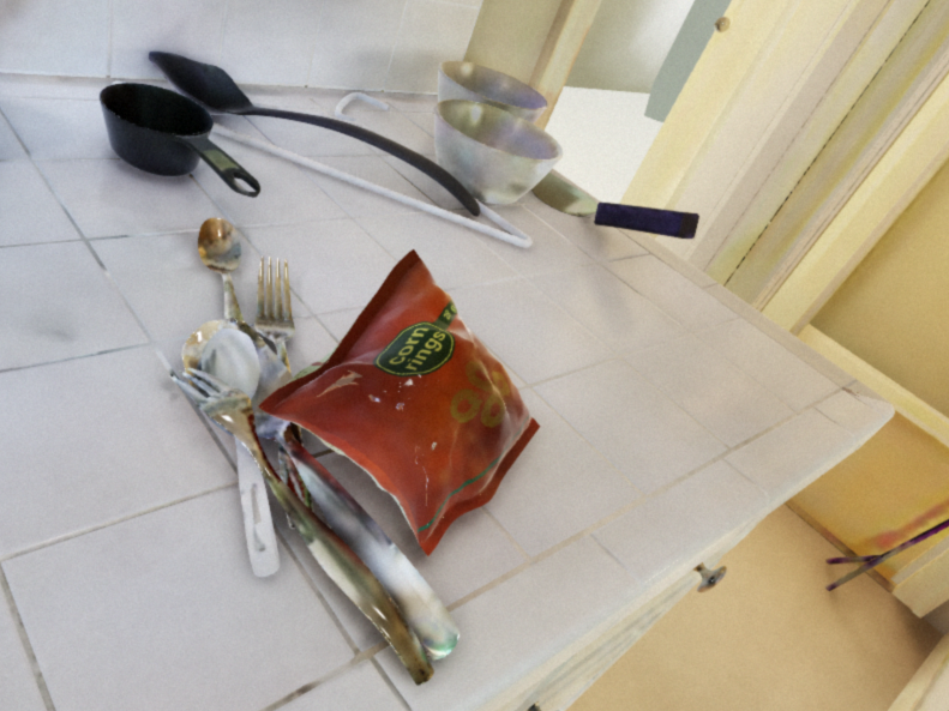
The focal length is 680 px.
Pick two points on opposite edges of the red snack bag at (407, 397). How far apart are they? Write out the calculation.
Real size: about 11.5 cm
Endpoints: (344, 336), (498, 485)
Size in the image = sqrt((498 - 344)^2 + (485 - 336)^2) = 214 px
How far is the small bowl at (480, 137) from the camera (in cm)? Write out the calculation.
Real size: about 13.3 cm
Endpoints: (440, 101), (534, 185)
Size in the image = sqrt((534 - 440)^2 + (185 - 101)^2) = 126 px
Distance = focal length * real size / size in the image = 680 * 13.3 / 126 = 71.8 cm
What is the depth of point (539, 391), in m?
0.47
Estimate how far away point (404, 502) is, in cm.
33.6
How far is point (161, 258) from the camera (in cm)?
46.1
